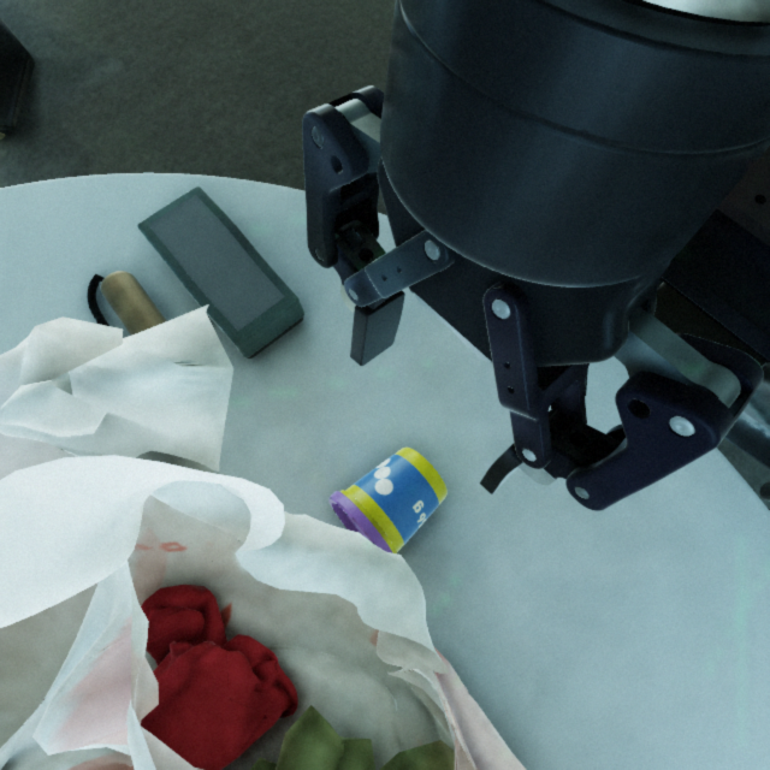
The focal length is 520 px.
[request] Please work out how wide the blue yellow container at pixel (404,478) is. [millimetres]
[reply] 46 millimetres
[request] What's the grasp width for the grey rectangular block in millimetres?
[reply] 53 millimetres
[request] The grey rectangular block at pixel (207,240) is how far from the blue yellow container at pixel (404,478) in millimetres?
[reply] 212 millimetres
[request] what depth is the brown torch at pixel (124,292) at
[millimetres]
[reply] 352 millimetres
